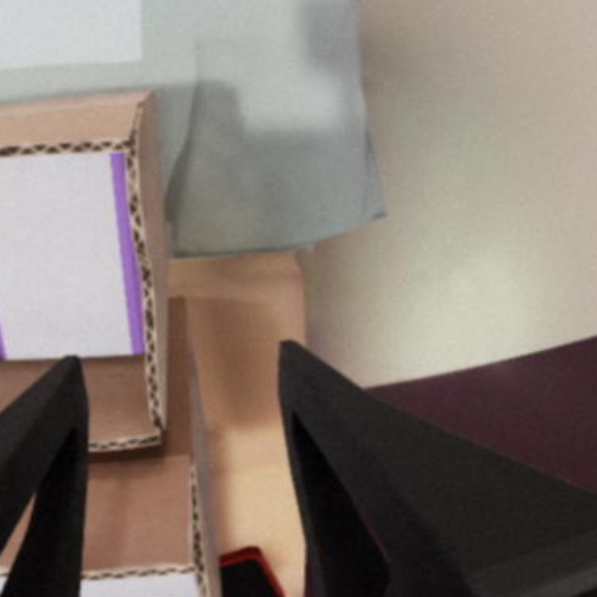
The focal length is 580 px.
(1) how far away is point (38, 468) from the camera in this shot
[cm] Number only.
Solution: 7.5
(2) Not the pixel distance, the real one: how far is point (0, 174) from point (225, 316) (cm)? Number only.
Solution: 16.9
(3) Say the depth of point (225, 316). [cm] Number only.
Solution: 33.6
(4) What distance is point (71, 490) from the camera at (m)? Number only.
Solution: 0.095
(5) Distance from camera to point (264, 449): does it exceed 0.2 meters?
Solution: yes
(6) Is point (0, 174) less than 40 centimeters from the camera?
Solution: yes
